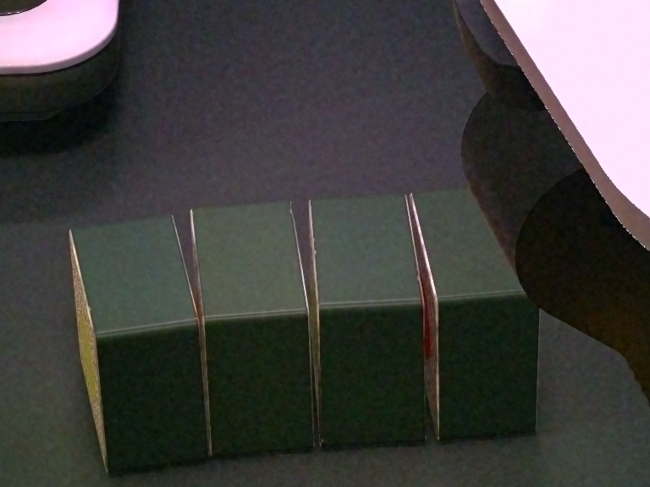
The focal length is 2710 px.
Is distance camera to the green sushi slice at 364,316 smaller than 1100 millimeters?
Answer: yep
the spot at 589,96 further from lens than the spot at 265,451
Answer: nope
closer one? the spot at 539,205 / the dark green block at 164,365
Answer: the spot at 539,205
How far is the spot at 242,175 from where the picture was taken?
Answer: about 636 millimeters
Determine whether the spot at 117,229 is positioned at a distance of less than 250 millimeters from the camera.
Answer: nope
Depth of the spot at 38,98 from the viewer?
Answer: about 620 millimeters
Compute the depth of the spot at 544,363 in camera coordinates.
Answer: about 581 millimeters
